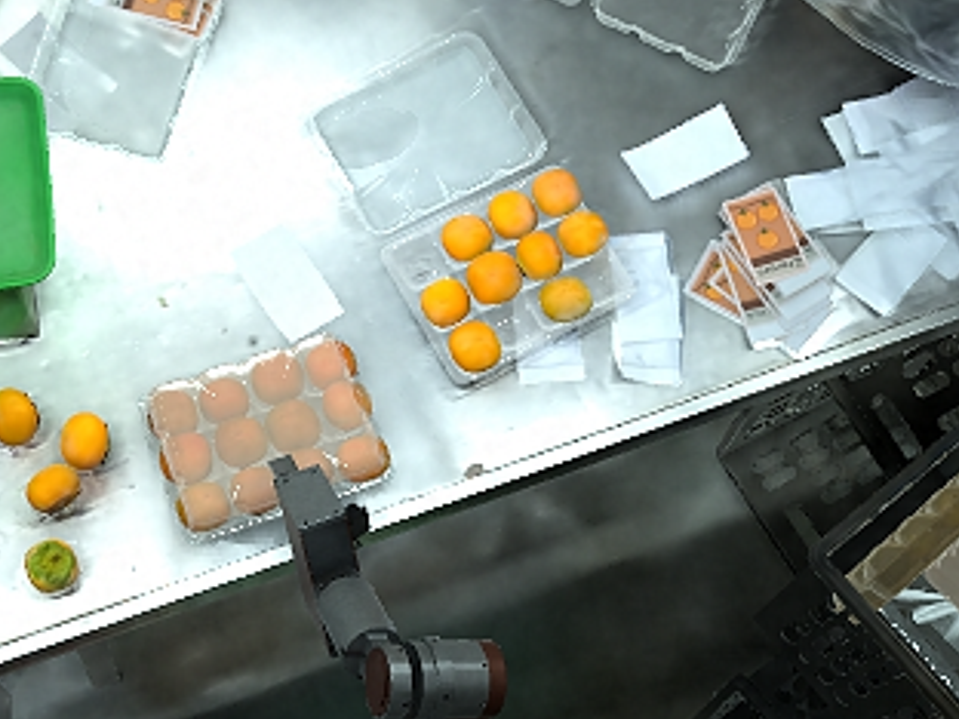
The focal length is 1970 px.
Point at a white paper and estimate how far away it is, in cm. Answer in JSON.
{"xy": [287, 275], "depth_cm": 197.7}
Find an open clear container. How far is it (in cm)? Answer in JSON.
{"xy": [465, 145], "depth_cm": 202.9}
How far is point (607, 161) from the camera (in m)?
2.04
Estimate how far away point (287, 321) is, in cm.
196.1
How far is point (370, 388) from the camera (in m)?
1.95
